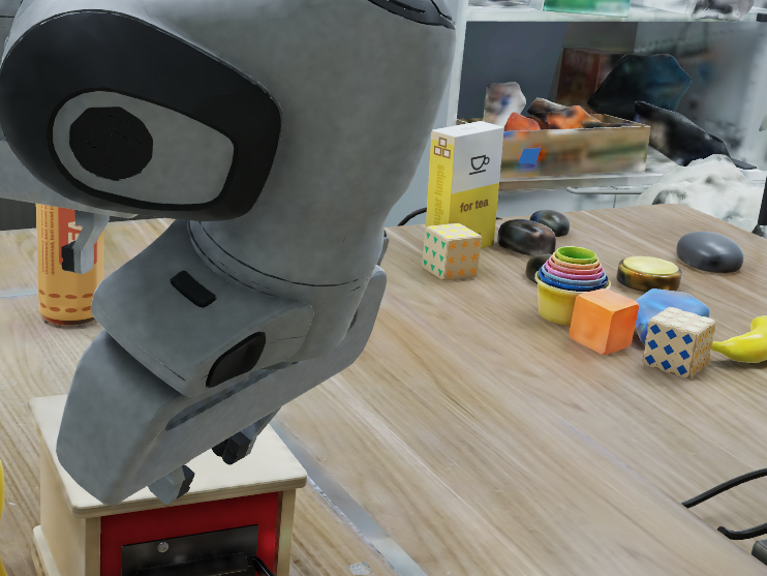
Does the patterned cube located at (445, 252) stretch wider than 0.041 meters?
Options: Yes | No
Yes

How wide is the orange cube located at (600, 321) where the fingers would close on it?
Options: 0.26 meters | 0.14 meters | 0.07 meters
0.07 meters

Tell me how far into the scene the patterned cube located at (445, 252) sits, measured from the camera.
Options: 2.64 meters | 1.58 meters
1.58 meters

